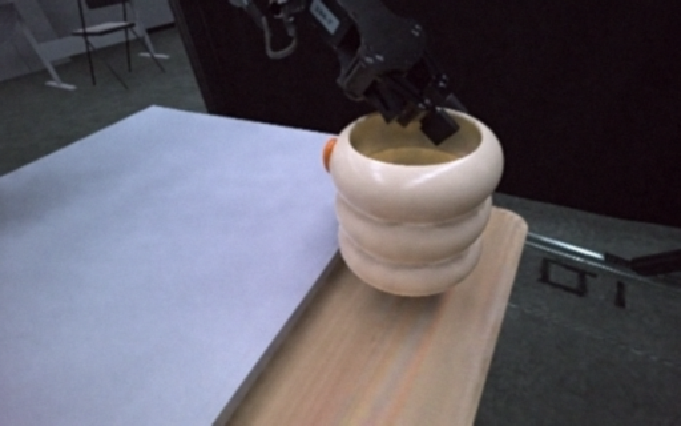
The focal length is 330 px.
Between the cream ribbed cup at (428, 234) and pixel (260, 203), the greater distance from the camera belongs to pixel (260, 203).
The range from the camera to pixel (112, 139) is 52 cm.
From where the picture was taken, pixel (577, 171) is about 97 cm away.
The photo places pixel (564, 265) at a depth of 102 cm.
The photo places pixel (228, 250) at a depth of 30 cm.
Relative to the camera, pixel (310, 228) sits at a depth of 32 cm.
The z-distance from the camera to pixel (262, 241) is 31 cm.
